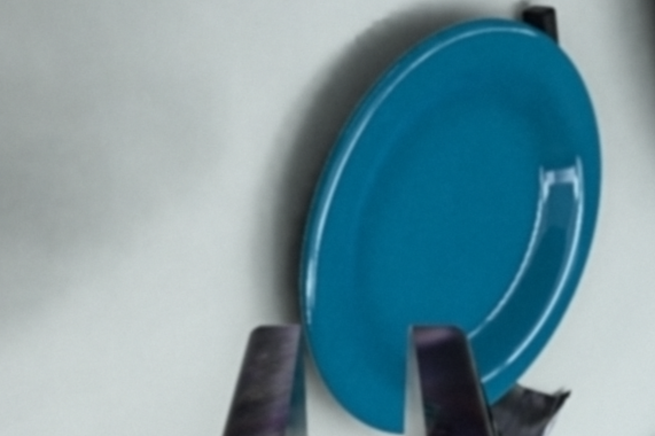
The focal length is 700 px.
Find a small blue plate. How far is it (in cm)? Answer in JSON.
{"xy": [501, 258], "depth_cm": 17.6}
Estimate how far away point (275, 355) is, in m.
0.07
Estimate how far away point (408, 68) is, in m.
0.13
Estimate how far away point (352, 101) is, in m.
0.14
